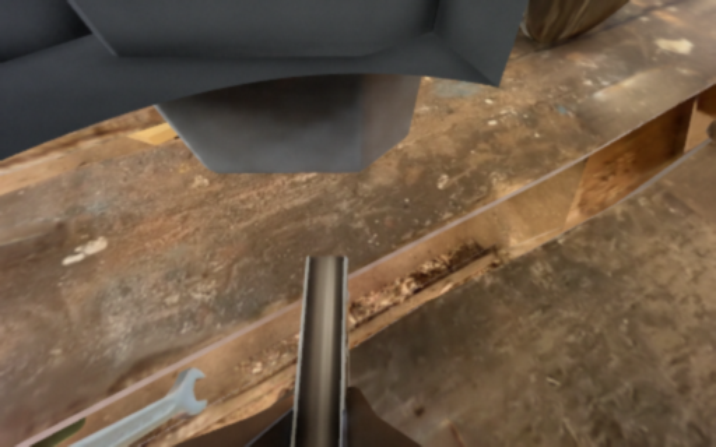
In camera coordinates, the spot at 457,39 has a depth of 1.7 cm.
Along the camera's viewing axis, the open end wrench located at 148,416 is 19.6 cm out.
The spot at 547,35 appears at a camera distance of 22.0 cm.
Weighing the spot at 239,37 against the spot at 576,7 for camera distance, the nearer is the spot at 239,37.
